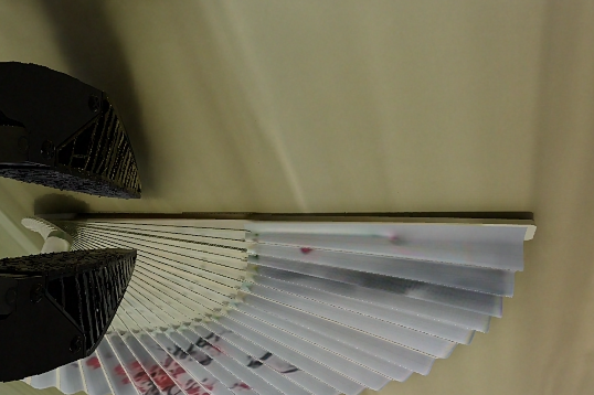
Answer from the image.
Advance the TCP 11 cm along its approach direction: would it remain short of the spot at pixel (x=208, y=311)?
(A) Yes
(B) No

B

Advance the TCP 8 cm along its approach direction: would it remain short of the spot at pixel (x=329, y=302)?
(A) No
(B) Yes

A

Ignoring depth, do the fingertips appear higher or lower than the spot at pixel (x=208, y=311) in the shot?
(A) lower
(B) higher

B

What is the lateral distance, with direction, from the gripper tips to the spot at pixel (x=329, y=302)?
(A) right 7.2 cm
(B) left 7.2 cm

A

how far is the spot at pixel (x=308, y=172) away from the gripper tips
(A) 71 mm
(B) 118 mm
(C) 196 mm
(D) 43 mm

A

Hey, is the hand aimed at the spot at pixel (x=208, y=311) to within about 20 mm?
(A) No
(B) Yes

A

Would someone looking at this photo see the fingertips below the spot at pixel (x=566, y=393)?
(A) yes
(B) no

B

